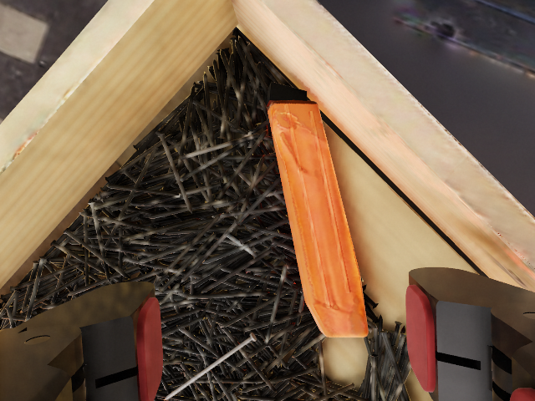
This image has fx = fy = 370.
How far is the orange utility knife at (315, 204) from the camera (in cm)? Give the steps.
Physical size: about 13.7 cm
Edge pixels: (292, 87), (342, 337)
Size in pixels = sqrt((342 - 292)^2 + (337 - 87)^2) = 255 px
Distance from the camera = focal length * physical size / size in pixels = 370 * 13.7 / 255 = 19.9 cm
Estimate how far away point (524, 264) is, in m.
0.141
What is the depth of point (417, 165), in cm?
15.0
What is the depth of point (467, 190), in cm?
13.8
